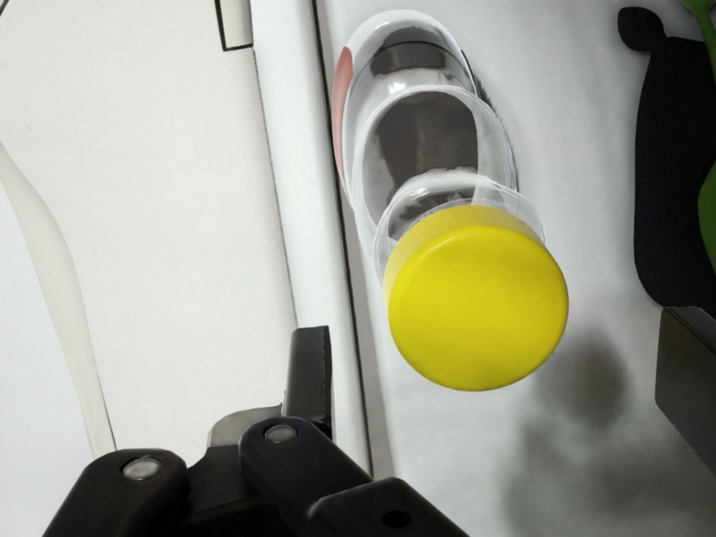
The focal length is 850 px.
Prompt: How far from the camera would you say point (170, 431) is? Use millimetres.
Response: I'd estimate 448 mm.

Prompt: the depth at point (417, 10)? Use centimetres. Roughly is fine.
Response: The depth is 40 cm.

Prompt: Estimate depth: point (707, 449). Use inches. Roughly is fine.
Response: I'd estimate 6 in.

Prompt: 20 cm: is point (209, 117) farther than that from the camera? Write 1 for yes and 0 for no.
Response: 1

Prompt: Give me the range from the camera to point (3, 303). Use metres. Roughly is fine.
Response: The depth is 0.43 m.

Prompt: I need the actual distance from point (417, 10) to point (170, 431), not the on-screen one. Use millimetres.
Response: Close to 248 mm.

